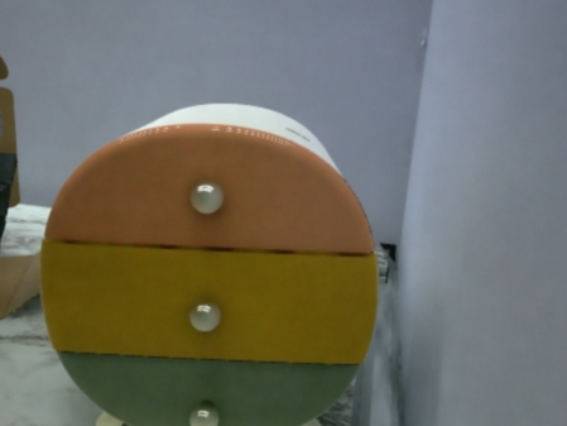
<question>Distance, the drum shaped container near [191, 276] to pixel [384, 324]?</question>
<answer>roughly 41.9 cm</answer>
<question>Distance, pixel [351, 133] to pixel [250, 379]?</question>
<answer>roughly 53.8 cm</answer>
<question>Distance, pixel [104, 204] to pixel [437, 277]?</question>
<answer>roughly 25.2 cm</answer>
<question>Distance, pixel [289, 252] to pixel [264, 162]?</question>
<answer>roughly 6.3 cm</answer>
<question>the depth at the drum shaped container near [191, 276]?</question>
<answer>roughly 35.1 cm</answer>
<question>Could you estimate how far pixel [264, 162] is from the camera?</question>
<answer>roughly 33.3 cm</answer>
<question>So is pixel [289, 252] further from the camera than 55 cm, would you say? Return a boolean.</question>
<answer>false</answer>
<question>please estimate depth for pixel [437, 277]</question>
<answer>roughly 41.2 cm</answer>
